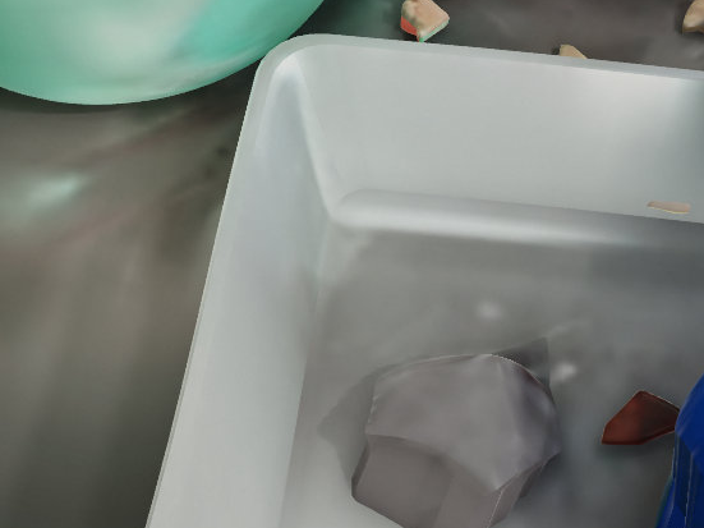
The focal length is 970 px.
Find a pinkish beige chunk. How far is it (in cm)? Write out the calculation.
Position in the image: (415, 5)
Edges: (403, 2), (437, 31)
Apparent span = sqrt((437 - 403)^2 + (31 - 2)^2) = 45 px
True span: about 2.4 cm
Distance from the camera = focal length * true span / apparent span = 970 * 2.4 / 45 = 51.7 cm
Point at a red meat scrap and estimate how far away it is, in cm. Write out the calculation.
Position in the image: (627, 426)
Edges: (640, 390), (640, 444)
Apparent span = 444 - 390 = 54 px
True span: about 2.3 cm
Distance from the camera = focal length * true span / apparent span = 970 * 2.3 / 54 = 41.3 cm
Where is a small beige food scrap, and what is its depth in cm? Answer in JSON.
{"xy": [702, 10], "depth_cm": 51.5}
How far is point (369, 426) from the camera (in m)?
0.385
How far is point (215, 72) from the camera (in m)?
0.476
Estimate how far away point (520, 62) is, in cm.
41.0
